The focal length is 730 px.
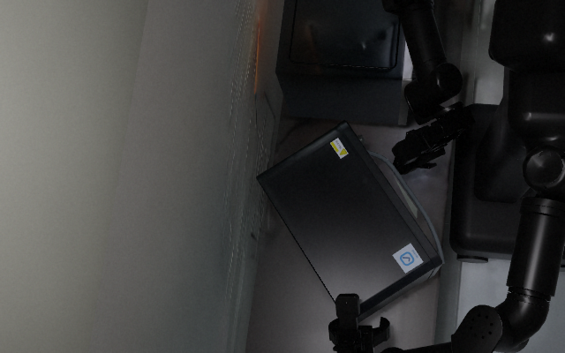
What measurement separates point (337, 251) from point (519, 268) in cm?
50.3

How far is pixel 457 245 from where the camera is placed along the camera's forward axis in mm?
2252

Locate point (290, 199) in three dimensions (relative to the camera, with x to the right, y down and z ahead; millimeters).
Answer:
(18, 56, 1750)

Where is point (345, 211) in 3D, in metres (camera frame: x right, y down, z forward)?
(0.150, 0.083, 1.726)

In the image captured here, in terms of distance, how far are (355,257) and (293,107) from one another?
1.666 feet

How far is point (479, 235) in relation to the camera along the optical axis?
2.203 m

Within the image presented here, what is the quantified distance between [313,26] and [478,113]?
2.514ft

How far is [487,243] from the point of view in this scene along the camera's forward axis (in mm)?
2202

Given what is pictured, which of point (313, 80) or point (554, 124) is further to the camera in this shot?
point (313, 80)

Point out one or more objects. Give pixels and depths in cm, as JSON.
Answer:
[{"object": "black oven", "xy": [320, 184], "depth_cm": 175.0}]

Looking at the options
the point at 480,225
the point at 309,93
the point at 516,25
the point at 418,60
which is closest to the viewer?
the point at 516,25

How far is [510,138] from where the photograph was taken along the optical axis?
4.592ft

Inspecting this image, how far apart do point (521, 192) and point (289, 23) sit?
32.98 inches

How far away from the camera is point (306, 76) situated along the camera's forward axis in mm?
1764

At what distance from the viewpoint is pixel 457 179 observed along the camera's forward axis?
228.6 cm

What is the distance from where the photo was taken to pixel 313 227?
172.7cm

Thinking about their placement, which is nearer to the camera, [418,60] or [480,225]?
[418,60]

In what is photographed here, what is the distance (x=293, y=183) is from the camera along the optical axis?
5.771ft
